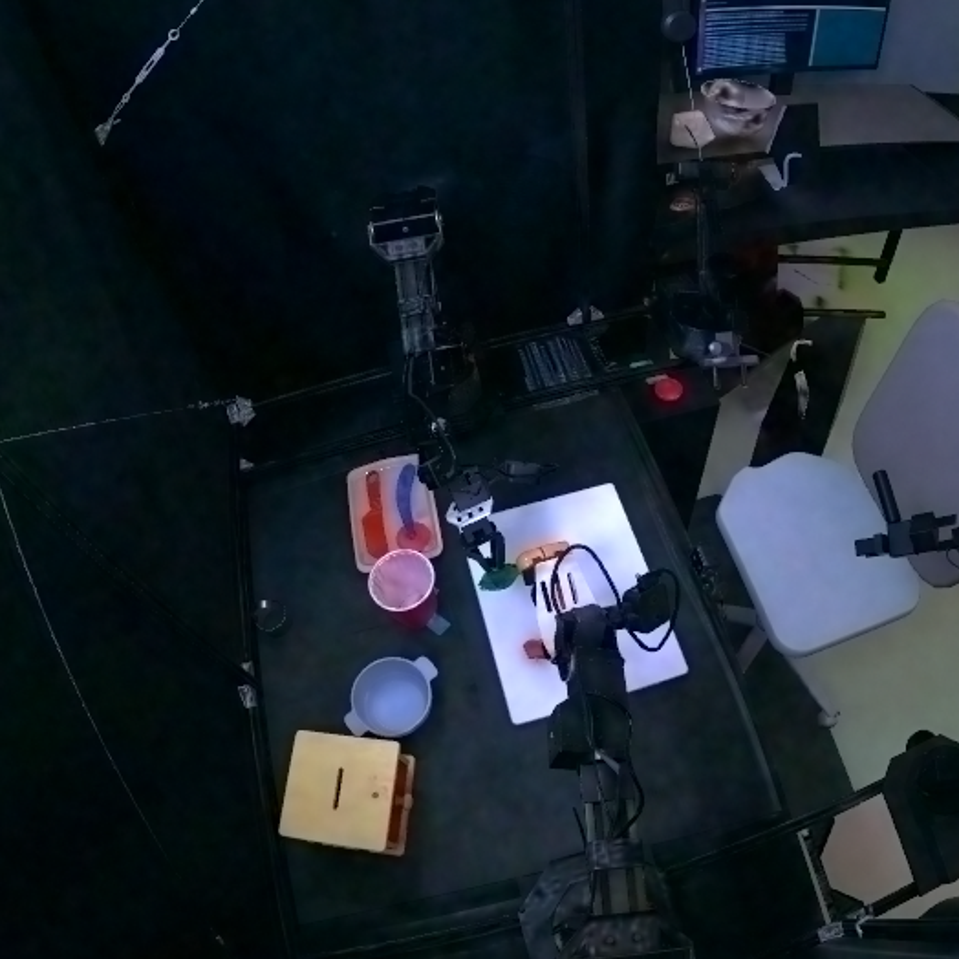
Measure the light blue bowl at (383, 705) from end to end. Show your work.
Physical span ≈ 12.1 cm
Edges: (388, 737), (393, 657)
Span in pixels = √((393 − 388)² + (737 − 657)²) = 80 px
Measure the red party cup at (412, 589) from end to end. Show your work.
Physical span ≈ 11.4 cm
Edges: (379, 560), (435, 609)
Span in pixels = √((435 − 379)² + (609 − 560)²) = 74 px
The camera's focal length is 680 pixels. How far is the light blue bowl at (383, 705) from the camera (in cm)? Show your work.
Distance from the camera = focal length × physical span ÷ span in pixels = 680 × 12.1 ÷ 80 = 102.8 cm
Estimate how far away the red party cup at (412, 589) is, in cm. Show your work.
Distance from the camera = focal length × physical span ÷ span in pixels = 680 × 11.4 ÷ 74 = 104.8 cm
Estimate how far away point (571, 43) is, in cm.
84.2
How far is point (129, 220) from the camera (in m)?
0.903
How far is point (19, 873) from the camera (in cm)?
39.2
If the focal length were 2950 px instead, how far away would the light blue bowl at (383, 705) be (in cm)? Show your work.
Distance from the camera = focal length × physical span ÷ span in pixels = 2950 × 12.1 ÷ 80 = 446.2 cm
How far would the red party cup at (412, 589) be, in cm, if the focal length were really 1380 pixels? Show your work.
Distance from the camera = focal length × physical span ÷ span in pixels = 1380 × 11.4 ÷ 74 = 212.6 cm
